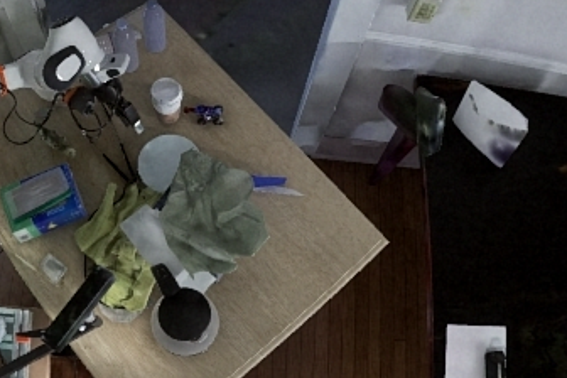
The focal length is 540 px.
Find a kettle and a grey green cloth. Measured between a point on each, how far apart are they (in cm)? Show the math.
Kettle: pixel (178, 318), depth ≈ 104.0 cm
Grey green cloth: pixel (194, 233), depth ≈ 109.4 cm
Difference in the image plane ≈ 17.1 cm
Depth difference = 109.4 - 104.0 = 5.4 cm
Total distance = sqrt(difference in the image plane^2 + depth difference^2) = sqrt(17.1^2 + 5.4^2) = 17.9 cm
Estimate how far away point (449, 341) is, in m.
1.394
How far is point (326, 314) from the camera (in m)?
2.148
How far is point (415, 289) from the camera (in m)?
2.224
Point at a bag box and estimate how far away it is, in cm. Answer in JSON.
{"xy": [32, 198], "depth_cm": 124.5}
